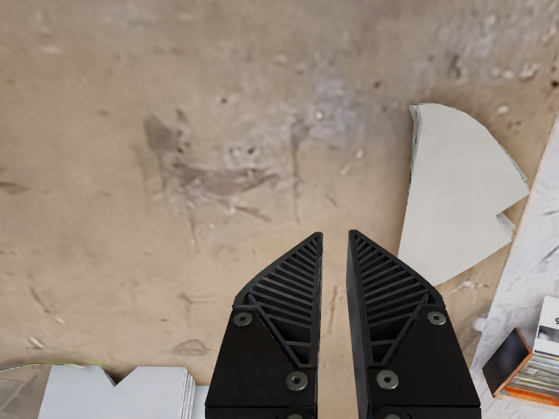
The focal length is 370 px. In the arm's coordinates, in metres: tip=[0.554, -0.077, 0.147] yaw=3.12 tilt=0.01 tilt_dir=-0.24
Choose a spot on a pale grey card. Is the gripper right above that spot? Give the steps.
Pale grey card: at (474, 176)
Spot straight below the gripper: (333, 200)
Offset right in the image: about 0.066 m
Offset up in the image: about 0.017 m
Image right, in the arm's axes = (cos(yaw), sin(yaw)) = (cos(3.12), sin(3.12)) = (-1.000, 0.022)
Image up, in the arm's axes = (-sin(yaw), cos(yaw)) = (-0.022, -1.000)
Move = offset right * image right + offset up * image up = 0.066 * (-1.000, 0.022) + 0.017 * (-0.022, -1.000) = (-0.066, -0.016) m
New position = tip + move = (0.554, -0.077) + (-0.066, -0.016) = (0.488, -0.093) m
Distance to move = sqrt((-0.066)^2 + (-0.016)^2) = 0.068 m
Lined up (within 0.02 m)? 0.068 >= 0.02, so no
